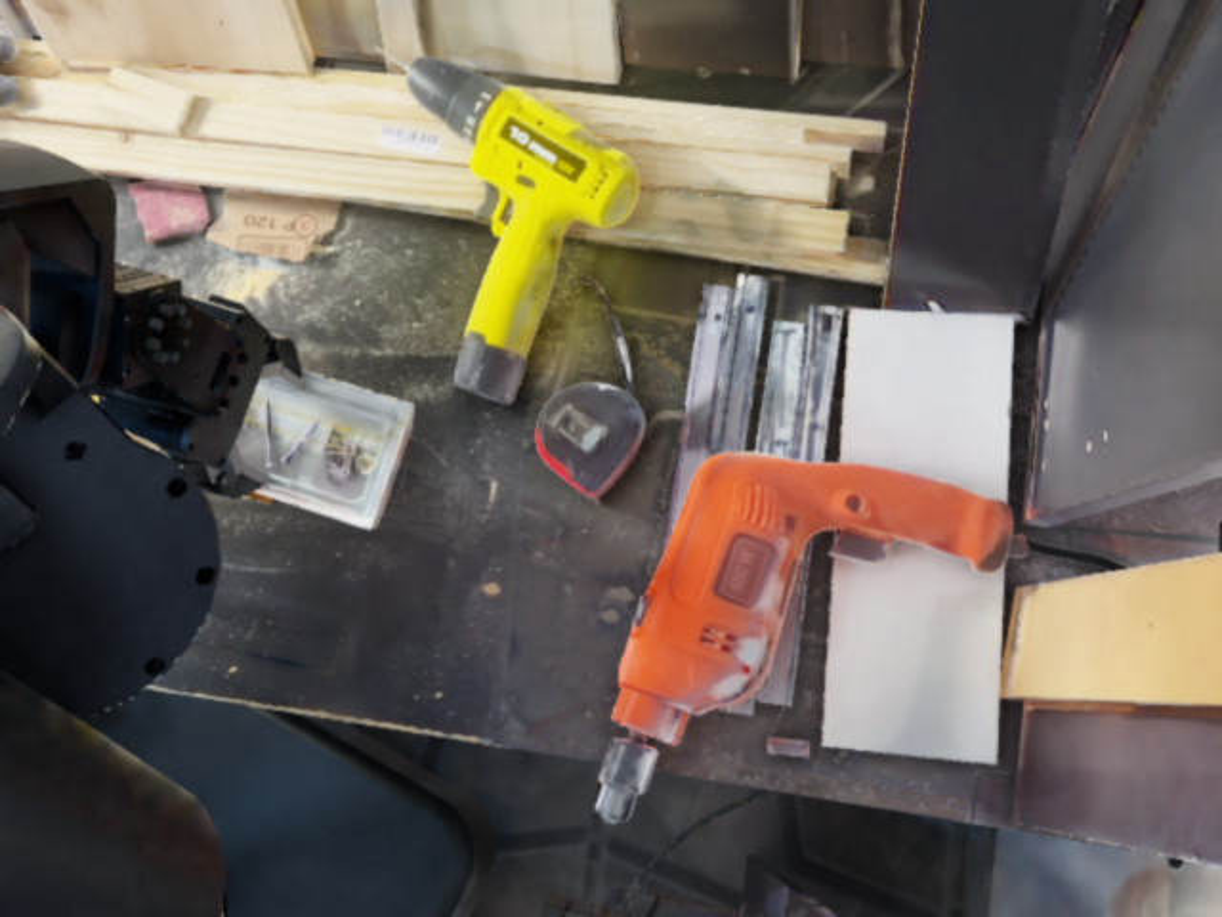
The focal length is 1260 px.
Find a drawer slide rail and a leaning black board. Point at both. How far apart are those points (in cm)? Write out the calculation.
Drawer slide rail: at (720, 308), depth ~ 82.6 cm
Leaning black board: at (1011, 123), depth ~ 69.4 cm
Offset across the image ~ 17.2 cm
Depth offset = 82.6 - 69.4 = 13.2 cm
Distance = sqrt(offset across the image**2 + depth offset**2) = sqrt(17.2**2 + 13.2**2) = 21.7 cm
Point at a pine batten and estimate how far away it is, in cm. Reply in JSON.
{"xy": [447, 146], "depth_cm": 85.3}
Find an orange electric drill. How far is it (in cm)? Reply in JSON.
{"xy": [665, 663], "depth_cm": 71.7}
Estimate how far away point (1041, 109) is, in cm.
68.4
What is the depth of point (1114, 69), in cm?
75.0
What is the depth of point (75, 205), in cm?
46.5
